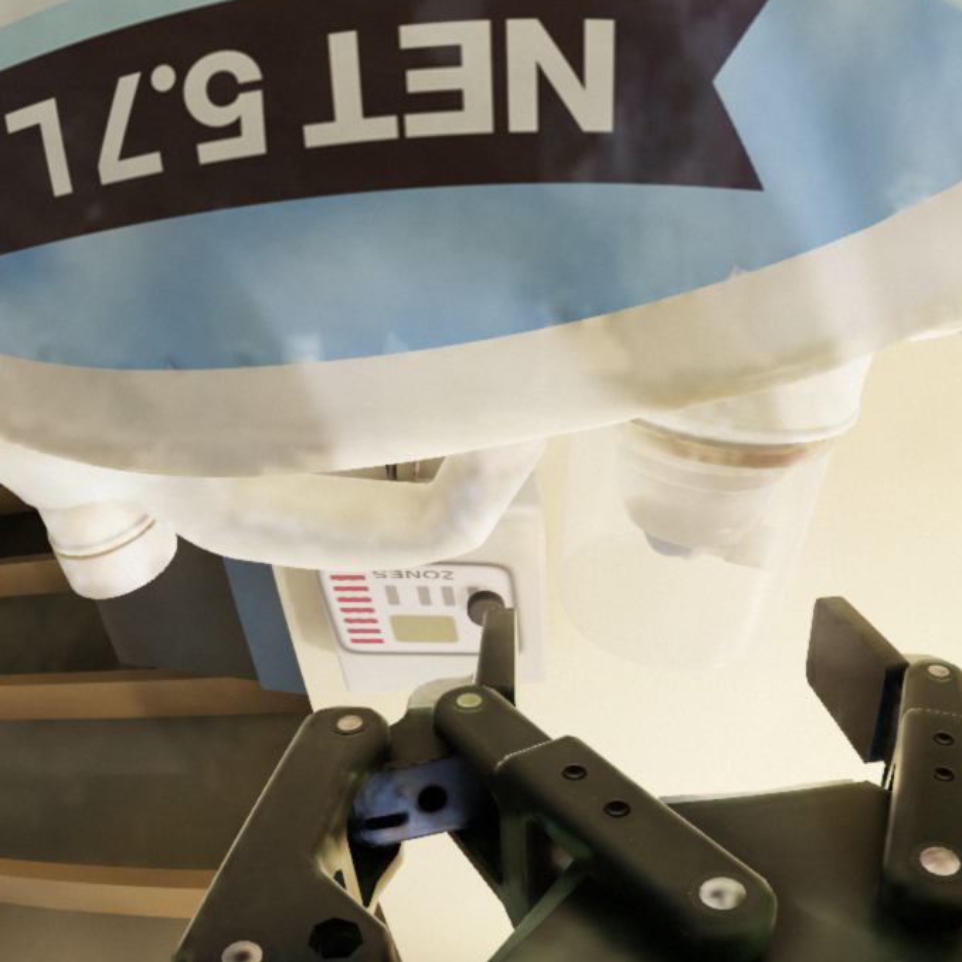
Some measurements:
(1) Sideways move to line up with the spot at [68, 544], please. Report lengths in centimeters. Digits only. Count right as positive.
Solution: -15.3
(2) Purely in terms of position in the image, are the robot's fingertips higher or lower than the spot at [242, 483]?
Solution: lower
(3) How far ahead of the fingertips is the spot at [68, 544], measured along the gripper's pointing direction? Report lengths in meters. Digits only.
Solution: 0.014
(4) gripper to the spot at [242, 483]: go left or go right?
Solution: left
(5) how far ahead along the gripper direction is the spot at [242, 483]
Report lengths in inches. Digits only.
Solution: 1.1
